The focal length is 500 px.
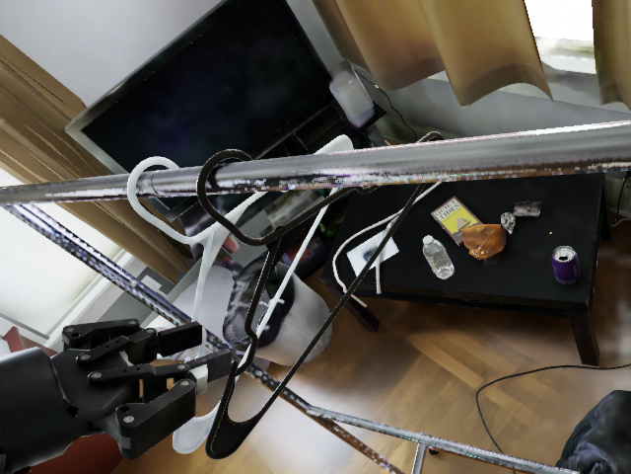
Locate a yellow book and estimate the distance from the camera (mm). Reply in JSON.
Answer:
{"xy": [460, 217], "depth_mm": 1718}

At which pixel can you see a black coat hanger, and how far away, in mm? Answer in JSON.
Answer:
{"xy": [217, 440], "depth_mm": 485}

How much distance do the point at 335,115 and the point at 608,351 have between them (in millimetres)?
1381

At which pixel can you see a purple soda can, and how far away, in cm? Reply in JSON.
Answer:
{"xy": [571, 273], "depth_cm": 137.2}

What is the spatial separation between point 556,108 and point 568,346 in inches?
33.16

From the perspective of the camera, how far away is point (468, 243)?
1585mm

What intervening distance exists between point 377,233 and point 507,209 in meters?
0.470

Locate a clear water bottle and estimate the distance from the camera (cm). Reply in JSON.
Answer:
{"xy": [432, 256], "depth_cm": 152.9}

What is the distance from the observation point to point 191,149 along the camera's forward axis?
2126mm

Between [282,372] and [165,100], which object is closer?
[165,100]

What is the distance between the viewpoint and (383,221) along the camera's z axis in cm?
188.8

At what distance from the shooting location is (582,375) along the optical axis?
168.9cm

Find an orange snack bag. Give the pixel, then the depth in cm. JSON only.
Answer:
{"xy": [477, 241], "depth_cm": 156.3}

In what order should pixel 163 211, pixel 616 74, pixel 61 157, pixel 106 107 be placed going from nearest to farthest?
1. pixel 616 74
2. pixel 106 107
3. pixel 61 157
4. pixel 163 211

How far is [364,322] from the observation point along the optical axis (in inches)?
83.05

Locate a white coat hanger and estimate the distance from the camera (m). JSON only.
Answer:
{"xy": [214, 240], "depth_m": 0.506}

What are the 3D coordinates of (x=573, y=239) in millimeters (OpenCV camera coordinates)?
(778, 7, 1501)

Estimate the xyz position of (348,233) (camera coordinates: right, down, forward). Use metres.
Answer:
(0.130, -0.014, 1.956)

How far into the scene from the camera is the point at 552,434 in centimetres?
163.3

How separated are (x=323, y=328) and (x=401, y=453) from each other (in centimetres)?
150.6

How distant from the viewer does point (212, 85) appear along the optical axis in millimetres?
1977

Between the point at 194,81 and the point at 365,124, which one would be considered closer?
the point at 194,81

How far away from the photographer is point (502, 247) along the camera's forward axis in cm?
155.7
